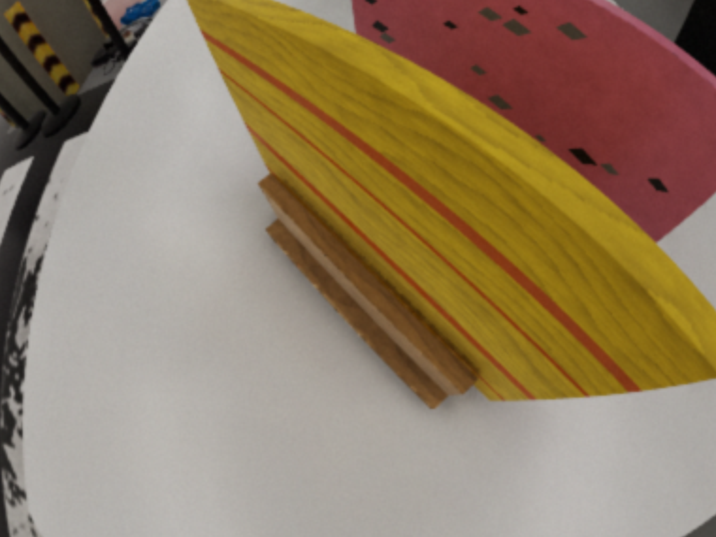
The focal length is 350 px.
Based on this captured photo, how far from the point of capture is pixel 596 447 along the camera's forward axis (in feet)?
0.43

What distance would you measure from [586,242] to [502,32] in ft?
0.28

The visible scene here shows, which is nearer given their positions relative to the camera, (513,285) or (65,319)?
(513,285)

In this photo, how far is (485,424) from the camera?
0.14m

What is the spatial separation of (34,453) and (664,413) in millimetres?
388

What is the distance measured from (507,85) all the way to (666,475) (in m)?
0.21

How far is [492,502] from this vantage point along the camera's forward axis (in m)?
0.13

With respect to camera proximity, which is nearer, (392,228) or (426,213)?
(426,213)

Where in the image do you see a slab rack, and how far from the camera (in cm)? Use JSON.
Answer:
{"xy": [402, 358], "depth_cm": 14.8}

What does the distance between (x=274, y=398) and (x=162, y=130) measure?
21.5 cm

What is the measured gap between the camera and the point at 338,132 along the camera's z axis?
0.07 metres

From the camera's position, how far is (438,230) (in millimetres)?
67

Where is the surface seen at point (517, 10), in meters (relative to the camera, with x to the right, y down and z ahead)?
(0.045, -0.071, 0.073)

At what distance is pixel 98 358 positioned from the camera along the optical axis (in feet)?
0.56

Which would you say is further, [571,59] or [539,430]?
[539,430]

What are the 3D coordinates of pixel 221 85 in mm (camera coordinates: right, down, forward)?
(-111, -145, 243)

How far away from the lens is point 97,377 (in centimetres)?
16.6

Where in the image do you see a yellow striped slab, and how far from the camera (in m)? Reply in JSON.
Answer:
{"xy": [421, 185], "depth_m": 0.059}

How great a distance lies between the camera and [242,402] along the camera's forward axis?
0.16m
